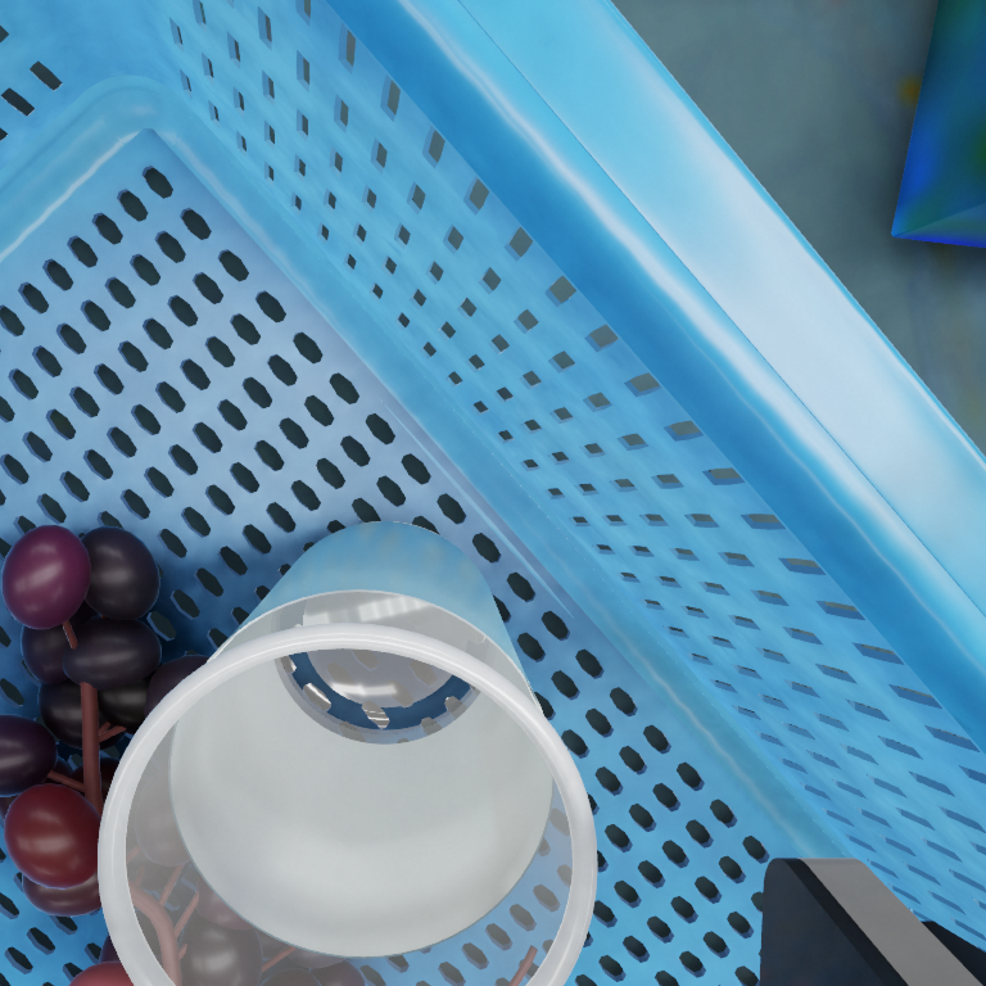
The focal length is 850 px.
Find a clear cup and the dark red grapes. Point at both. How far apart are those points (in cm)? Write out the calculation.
Clear cup: pixel (426, 863), depth ≈ 13.6 cm
Dark red grapes: pixel (100, 660), depth ≈ 17.5 cm
Offset across the image ≈ 7.2 cm
Depth offset = 17.5 - 13.6 = 3.9 cm
Total distance = sqrt(offset across the image^2 + depth offset^2) = sqrt(7.2^2 + 3.9^2) = 8.2 cm
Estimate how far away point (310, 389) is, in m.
0.188
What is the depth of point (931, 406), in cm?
9.1
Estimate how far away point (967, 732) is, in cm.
10.4
